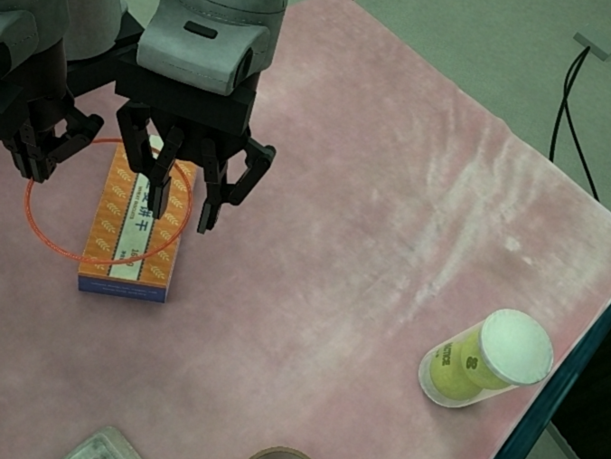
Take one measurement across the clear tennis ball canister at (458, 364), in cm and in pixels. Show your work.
Physical size ≈ 7.1 cm
Edge pixels: (446, 341), (477, 401)
Size in the image = √((477 - 446)² + (401 - 341)²) = 68 px
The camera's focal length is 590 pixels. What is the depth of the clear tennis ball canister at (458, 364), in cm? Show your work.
Depth = focal length × physical size / size in the image = 590 × 7.1 / 68 = 61.6 cm
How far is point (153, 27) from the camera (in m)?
0.382
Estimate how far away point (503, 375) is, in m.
0.561
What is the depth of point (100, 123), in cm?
47.8
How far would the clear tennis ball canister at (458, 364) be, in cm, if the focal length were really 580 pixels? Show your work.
Depth = focal length × physical size / size in the image = 580 × 7.1 / 68 = 60.6 cm
